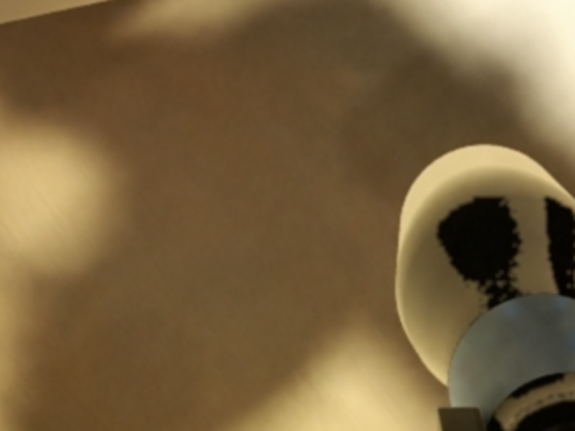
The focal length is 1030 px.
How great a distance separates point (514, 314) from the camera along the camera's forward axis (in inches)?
7.21

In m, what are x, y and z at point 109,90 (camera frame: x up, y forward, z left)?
(0.058, 0.488, 0.083)

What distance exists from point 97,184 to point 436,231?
0.282m

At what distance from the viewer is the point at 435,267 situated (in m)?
0.237

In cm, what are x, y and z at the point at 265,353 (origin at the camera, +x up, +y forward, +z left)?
(-6.8, 50.8, 1.1)

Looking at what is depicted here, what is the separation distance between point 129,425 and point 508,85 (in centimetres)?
25.2

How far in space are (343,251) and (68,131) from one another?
0.142 m

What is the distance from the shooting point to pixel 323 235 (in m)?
0.490

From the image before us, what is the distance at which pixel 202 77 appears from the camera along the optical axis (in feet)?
1.576

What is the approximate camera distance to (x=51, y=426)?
53.4 cm

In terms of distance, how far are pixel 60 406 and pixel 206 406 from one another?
75 mm

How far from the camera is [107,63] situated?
48.5 centimetres

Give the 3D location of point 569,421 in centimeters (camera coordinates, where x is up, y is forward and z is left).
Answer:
(-2.8, 14.0, -3.9)

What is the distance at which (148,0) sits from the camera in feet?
1.560

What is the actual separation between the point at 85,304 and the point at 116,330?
0.064ft

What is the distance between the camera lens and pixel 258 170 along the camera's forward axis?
1.597ft

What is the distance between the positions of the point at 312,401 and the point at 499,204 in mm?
285

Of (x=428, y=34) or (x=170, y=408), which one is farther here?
(x=170, y=408)

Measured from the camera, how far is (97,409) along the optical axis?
0.528 metres
